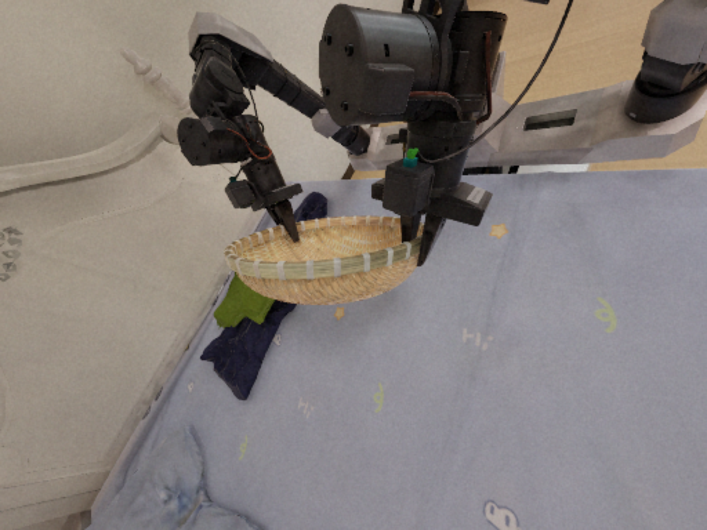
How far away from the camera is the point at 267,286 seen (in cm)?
24.2

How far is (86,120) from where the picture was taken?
72.4 cm

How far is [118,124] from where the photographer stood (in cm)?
77.5

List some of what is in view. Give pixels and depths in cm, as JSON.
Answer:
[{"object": "woven basket", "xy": [311, 287], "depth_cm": 23.2}]

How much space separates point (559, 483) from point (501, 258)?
0.357m

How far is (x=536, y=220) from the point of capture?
0.484 meters

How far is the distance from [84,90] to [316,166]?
0.910 m

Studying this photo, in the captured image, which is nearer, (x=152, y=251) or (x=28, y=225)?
(x=28, y=225)

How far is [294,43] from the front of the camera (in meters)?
1.145

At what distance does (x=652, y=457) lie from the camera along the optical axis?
29.9 cm

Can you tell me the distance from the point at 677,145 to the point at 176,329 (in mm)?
1464

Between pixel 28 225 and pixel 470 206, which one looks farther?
pixel 28 225

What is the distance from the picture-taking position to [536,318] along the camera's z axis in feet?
1.374

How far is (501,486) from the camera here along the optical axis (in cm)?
35.6

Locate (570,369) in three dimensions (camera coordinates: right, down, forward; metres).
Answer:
(0.341, 0.163, 0.370)

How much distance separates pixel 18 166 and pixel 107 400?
0.775 m

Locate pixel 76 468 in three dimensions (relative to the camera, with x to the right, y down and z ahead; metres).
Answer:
(-0.956, 0.703, 0.815)

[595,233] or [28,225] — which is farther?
[28,225]
